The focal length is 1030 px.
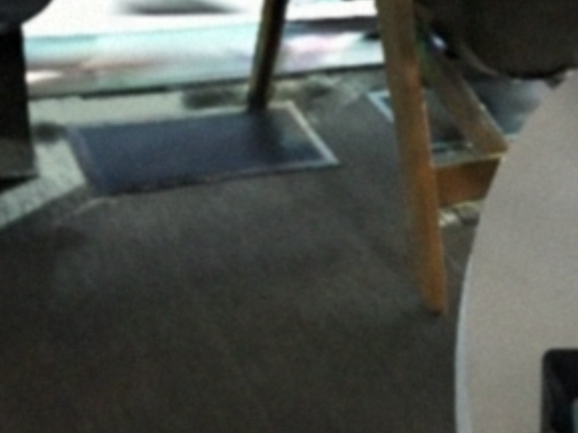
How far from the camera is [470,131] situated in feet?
5.518

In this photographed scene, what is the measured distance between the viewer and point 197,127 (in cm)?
193.6

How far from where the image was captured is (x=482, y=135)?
1653 millimetres

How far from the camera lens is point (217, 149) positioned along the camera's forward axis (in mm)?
1876
